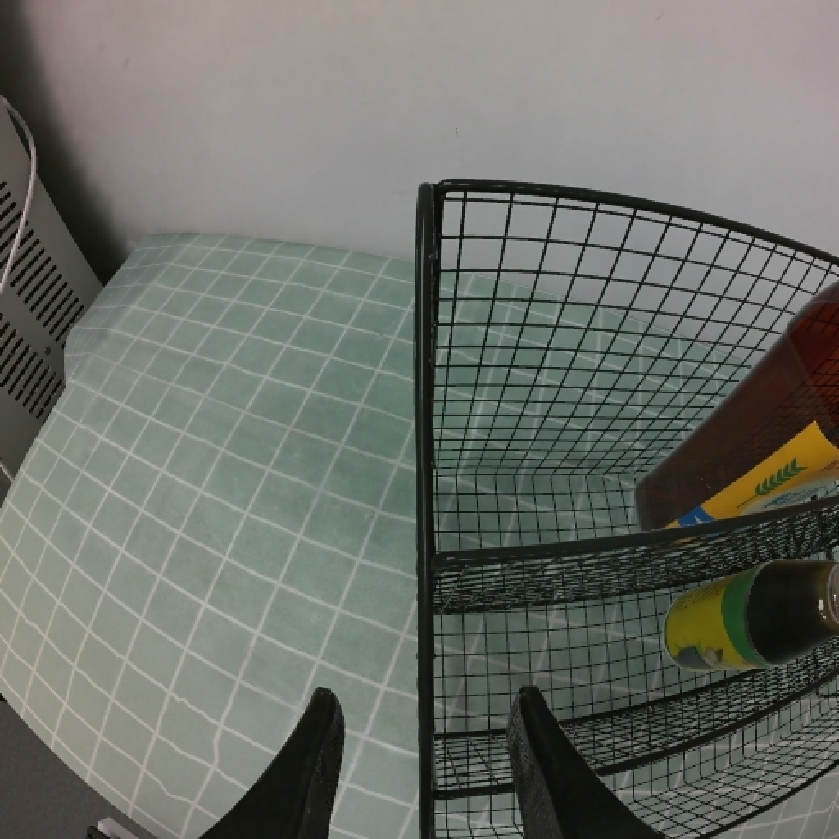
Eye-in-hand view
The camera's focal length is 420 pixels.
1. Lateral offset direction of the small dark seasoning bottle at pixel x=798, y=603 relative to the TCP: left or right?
right
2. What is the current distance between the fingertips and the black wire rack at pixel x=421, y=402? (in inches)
3.3
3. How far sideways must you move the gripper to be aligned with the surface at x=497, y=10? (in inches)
right 2.1
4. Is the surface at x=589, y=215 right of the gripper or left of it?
right
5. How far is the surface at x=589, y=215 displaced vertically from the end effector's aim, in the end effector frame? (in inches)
up 7.1
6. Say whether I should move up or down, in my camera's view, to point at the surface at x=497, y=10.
up
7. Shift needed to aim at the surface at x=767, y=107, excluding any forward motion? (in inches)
right 10.1 / up 10.8
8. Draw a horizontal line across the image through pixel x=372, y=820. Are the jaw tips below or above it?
above
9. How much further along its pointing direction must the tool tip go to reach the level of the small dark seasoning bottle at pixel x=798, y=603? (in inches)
0.6
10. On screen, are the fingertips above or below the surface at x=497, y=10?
below
